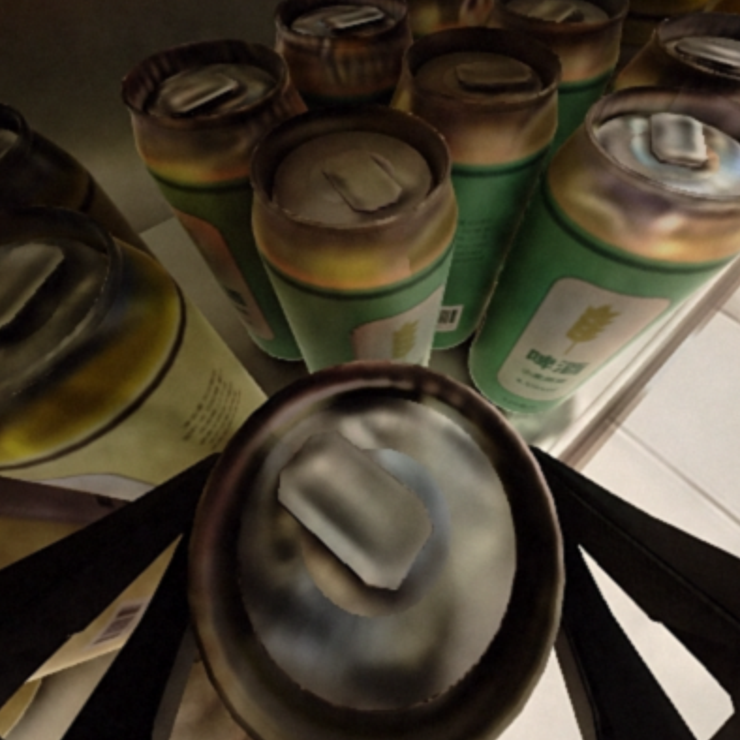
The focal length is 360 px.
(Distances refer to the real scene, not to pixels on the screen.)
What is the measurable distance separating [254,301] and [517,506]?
0.503ft

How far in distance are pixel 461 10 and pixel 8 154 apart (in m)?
0.191

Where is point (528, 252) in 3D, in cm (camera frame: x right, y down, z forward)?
(6.0, -4.5, 12.9)

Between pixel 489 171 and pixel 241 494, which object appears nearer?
pixel 241 494

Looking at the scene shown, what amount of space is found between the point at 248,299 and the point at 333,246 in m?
0.103

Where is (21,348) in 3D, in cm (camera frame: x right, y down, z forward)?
(-7.3, -0.5, 7.9)

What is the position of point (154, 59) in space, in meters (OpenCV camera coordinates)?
(-0.076, -0.112, 0.124)

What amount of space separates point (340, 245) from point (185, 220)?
88 millimetres

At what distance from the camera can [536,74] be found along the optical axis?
0.399 ft

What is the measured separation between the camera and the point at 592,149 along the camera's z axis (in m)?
0.095

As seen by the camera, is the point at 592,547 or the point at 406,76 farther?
the point at 406,76

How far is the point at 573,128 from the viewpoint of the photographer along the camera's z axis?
0.521ft

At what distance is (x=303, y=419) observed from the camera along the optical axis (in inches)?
2.84

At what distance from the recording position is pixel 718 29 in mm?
130

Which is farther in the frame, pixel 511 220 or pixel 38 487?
pixel 511 220

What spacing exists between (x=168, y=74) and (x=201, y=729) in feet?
0.816

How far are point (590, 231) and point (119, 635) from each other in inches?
8.81

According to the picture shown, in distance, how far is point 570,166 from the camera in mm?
103

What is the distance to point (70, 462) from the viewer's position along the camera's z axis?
0.088 m

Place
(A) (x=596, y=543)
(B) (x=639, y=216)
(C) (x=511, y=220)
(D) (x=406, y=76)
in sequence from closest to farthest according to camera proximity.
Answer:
(A) (x=596, y=543)
(B) (x=639, y=216)
(D) (x=406, y=76)
(C) (x=511, y=220)

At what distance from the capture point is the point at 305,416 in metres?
0.072

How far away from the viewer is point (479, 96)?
116 mm

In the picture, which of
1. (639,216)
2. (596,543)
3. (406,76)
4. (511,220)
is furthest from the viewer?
(511,220)
